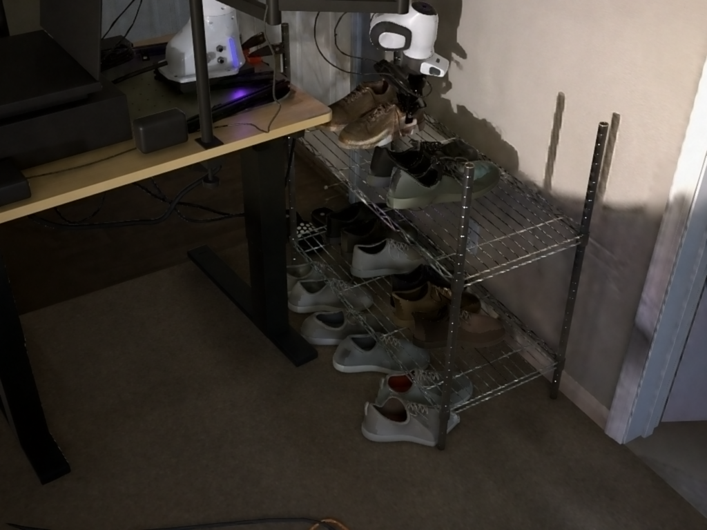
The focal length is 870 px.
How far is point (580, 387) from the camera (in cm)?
245.2
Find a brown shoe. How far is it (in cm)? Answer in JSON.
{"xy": [364, 130], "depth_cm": 245.0}
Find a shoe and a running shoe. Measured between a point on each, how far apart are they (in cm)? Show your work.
Shoe: at (416, 193), depth ≈ 221.1 cm
Running shoe: at (397, 419), depth ≈ 238.7 cm
Gap across the image ≈ 61.1 cm
Depth gap = 238.7 - 221.1 = 17.6 cm
Distance = √(gap across the image² + depth gap²) = √(61.1² + 17.6²) = 63.6 cm
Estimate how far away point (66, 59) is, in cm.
197.4
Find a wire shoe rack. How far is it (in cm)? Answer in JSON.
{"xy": [594, 178], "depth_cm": 204.7}
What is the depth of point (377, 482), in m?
2.25
